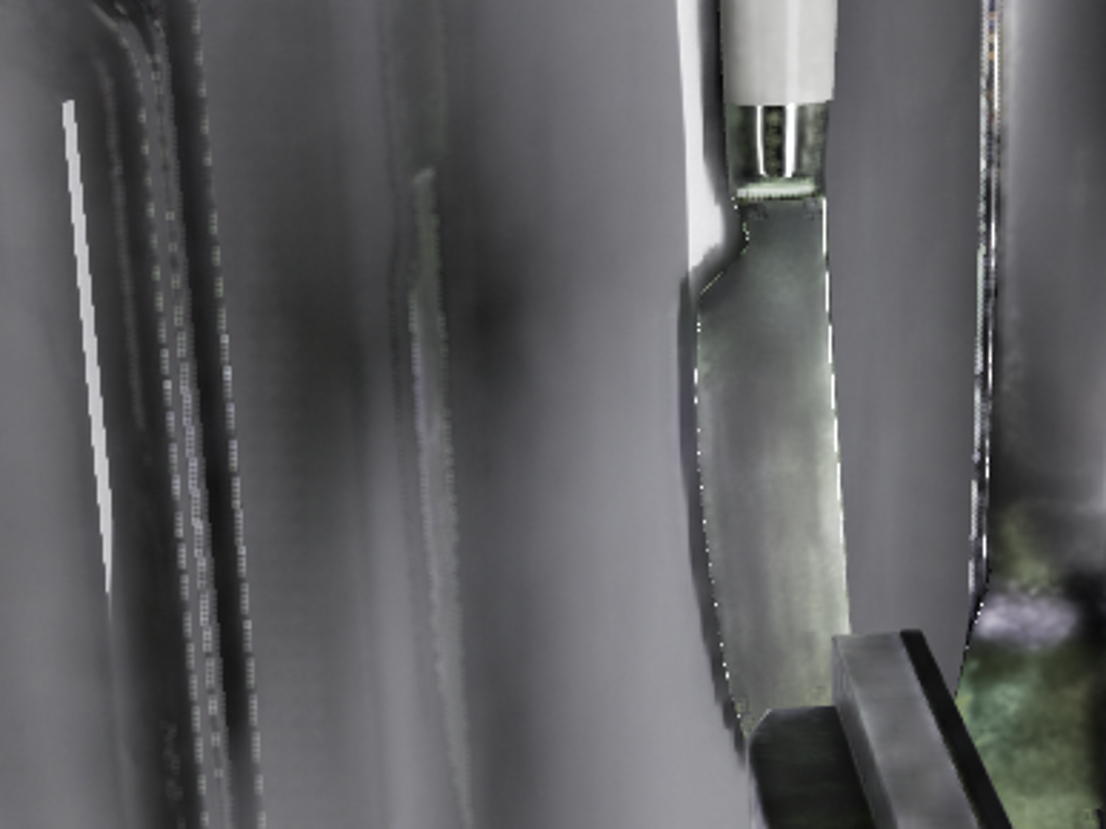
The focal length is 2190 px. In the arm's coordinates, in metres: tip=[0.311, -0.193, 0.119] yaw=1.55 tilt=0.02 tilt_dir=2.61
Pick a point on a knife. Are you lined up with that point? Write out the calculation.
Knife: at (758, 375)
Spot straight below the gripper: (833, 418)
Gap right in the picture: about -0.009 m
Gap up in the picture: about 0.008 m
Picture right, in the arm's axes = (cos(yaw), sin(yaw)) = (cos(1.55), sin(1.55)) = (0.021, 1.000)
Picture up, in the arm's axes = (-sin(yaw), cos(yaw)) = (-1.000, 0.021)
Move = gap right * picture right + gap up * picture up = -0.009 * (0.021, 1.000) + 0.008 * (-1.000, 0.021) = (-0.008, -0.009) m
New position = tip + move = (0.311, -0.193) + (-0.008, -0.009) = (0.303, -0.202) m
Length of the move = sqrt((-0.008)^2 + (-0.009)^2) = 0.012 m
Lined up (within 0.02 m)? 0.012 < 0.02, so yes
